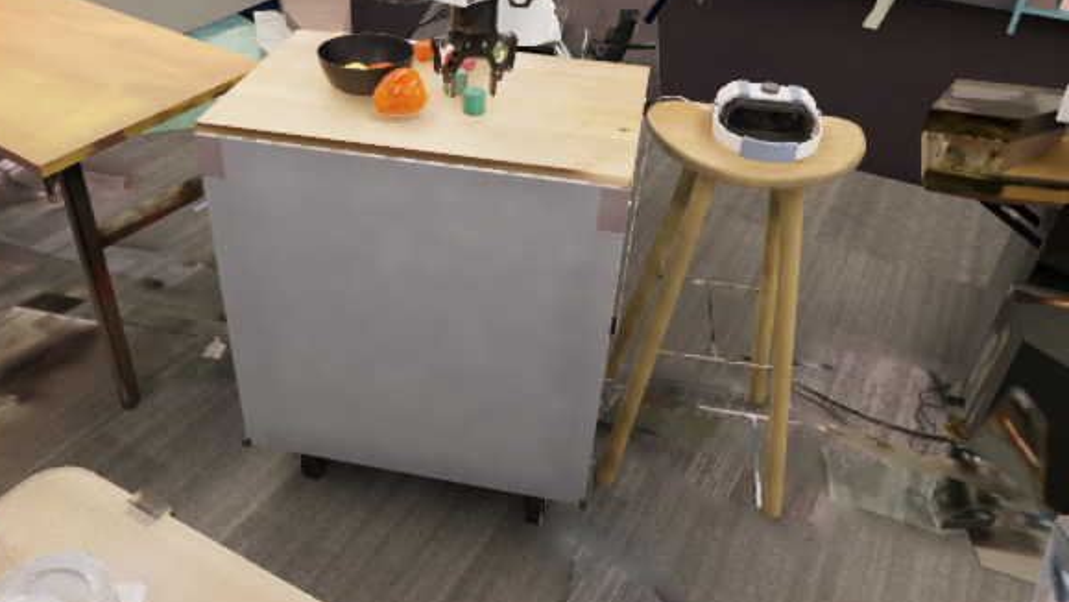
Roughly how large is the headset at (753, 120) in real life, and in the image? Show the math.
Actual size ≈ 20.8 cm
Edges: (710, 116), (821, 128)
Size in pixels = √((821 - 710)² + (128 - 116)²) = 112 px
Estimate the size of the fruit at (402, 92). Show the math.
Actual size ≈ 8.3 cm
Edges: (374, 92), (426, 92)
Size in pixels = 426 - 374 = 52 px
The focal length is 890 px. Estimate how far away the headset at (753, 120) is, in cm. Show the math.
Distance = focal length · actual size / size in pixels = 890 · 20.8 / 112 = 165.3 cm
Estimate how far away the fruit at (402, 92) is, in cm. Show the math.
Distance = focal length · actual size / size in pixels = 890 · 8.3 / 52 = 142.1 cm
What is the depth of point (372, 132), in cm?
143.6
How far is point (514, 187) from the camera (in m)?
1.387
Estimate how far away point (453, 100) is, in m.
1.545
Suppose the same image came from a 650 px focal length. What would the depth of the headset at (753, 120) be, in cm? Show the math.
Distance = focal length · actual size / size in pixels = 650 · 20.8 / 112 = 120.7 cm
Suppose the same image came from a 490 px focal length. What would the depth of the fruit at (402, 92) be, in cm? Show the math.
Distance = focal length · actual size / size in pixels = 490 · 8.3 / 52 = 78.2 cm
